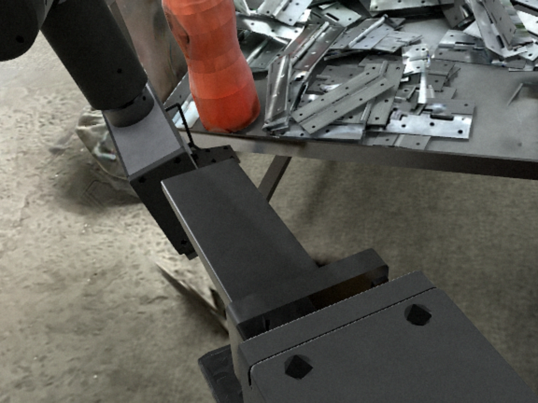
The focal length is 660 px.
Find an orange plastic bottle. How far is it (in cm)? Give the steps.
Location: (231, 105)
Edge pixels: (187, 69), (241, 51)
Apparent size = √((241 - 187)² + (69 - 51)²) = 57 px
Physical size ≈ 7.4 cm
Distance = focal length · physical size / apparent size = 660 · 7.4 / 57 = 85.7 cm
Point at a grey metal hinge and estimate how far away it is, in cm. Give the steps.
Location: (372, 89)
Edge pixels: (299, 124), (383, 76)
Apparent size = √((383 - 299)² + (124 - 76)²) = 97 px
Physical size ≈ 13.0 cm
Distance = focal length · physical size / apparent size = 660 · 13.0 / 97 = 88.5 cm
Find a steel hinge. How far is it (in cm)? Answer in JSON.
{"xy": [460, 44], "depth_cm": 92.8}
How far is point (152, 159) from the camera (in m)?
0.45
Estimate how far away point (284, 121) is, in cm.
85.5
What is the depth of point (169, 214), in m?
0.47
